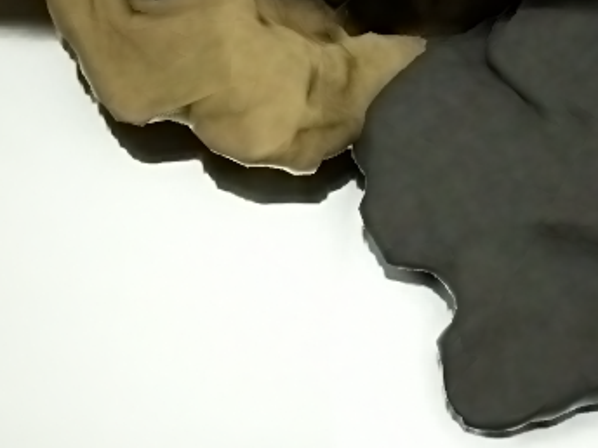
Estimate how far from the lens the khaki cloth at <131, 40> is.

11.1 in

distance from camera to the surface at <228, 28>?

10.8 in

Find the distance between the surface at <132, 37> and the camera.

11.1 in

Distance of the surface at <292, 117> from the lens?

10.6 in

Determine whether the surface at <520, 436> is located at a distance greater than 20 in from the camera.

no

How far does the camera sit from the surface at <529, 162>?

10.7 in

